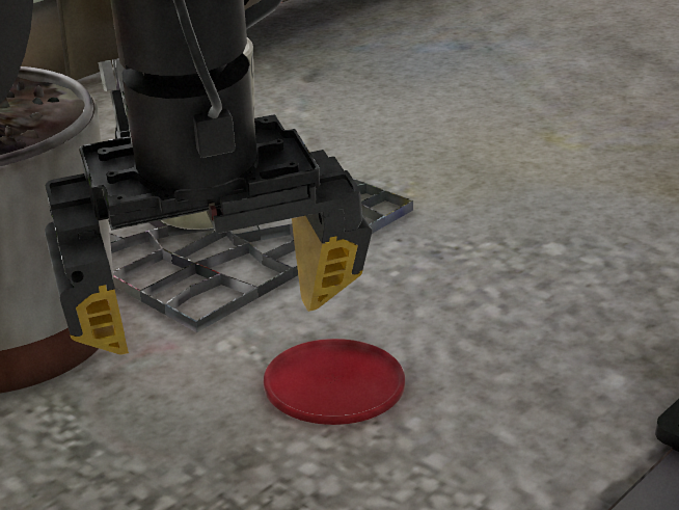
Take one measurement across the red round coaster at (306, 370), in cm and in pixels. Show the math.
Physical span ≈ 8.6 cm
Edge pixels: (262, 381), (404, 381)
Span in pixels = 404 − 262 = 142 px
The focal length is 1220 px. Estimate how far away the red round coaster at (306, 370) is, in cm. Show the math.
Distance from the camera = focal length × physical span ÷ span in pixels = 1220 × 8.6 ÷ 142 = 73.9 cm
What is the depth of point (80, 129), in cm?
72.4
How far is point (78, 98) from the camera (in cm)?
77.8
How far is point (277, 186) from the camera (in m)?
0.551
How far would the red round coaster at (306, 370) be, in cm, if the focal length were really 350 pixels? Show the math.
Distance from the camera = focal length × physical span ÷ span in pixels = 350 × 8.6 ÷ 142 = 21.2 cm
